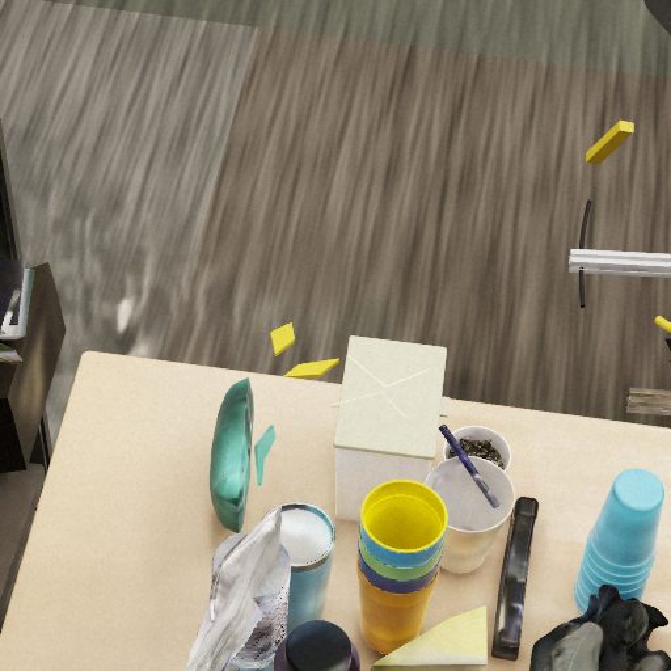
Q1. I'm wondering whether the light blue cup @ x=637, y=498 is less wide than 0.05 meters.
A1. No.

